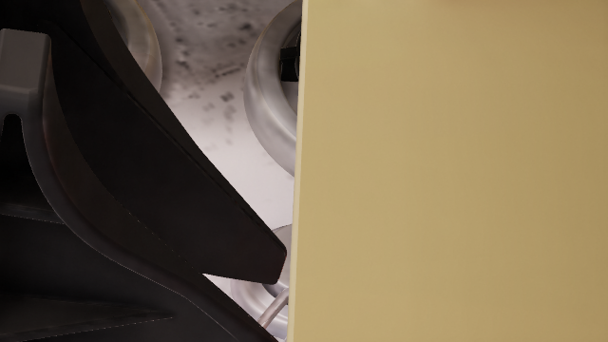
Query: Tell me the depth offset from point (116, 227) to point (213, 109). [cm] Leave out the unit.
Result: 27.6
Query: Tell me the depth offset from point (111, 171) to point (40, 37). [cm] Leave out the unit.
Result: -7.9
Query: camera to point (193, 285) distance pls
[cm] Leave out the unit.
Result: 45.3
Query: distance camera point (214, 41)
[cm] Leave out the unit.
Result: 74.2
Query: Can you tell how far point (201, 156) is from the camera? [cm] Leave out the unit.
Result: 48.2
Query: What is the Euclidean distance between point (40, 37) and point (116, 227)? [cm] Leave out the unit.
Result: 5.1
